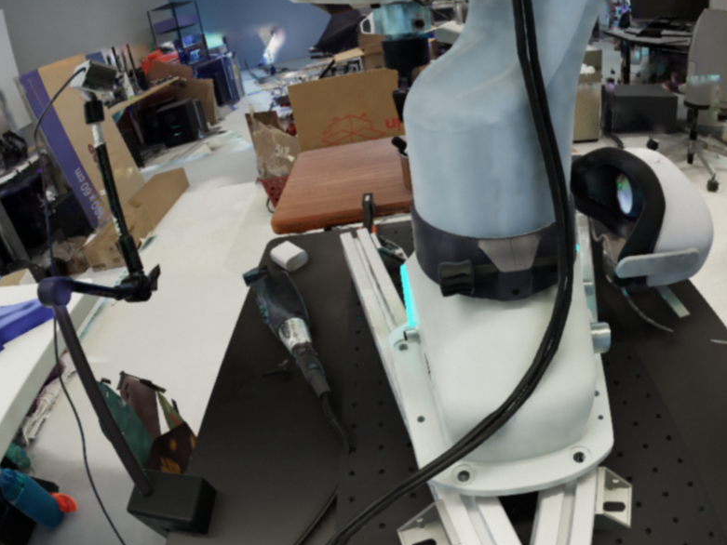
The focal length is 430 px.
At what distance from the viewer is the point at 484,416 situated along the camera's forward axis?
9.51 inches

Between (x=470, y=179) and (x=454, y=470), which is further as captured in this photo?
(x=454, y=470)

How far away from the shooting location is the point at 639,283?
361 millimetres

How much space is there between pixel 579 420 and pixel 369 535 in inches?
7.23

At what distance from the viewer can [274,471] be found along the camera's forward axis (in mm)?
372

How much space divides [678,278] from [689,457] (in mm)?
180

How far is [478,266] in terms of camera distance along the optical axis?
24.1 centimetres

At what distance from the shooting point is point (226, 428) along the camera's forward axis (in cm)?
42.0

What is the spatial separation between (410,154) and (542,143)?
3.49 inches

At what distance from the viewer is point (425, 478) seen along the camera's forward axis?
0.787 feet

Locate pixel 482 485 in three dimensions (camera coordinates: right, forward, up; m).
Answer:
(0.075, 0.250, -0.143)

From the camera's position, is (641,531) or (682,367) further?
(682,367)

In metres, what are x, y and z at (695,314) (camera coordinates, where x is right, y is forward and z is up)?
(0.388, 0.395, -0.065)

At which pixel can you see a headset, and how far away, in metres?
(637, 199), 0.407 metres

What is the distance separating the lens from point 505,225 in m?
0.238

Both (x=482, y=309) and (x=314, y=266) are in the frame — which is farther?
(x=314, y=266)

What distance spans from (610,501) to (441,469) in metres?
0.161

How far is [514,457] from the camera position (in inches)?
9.97
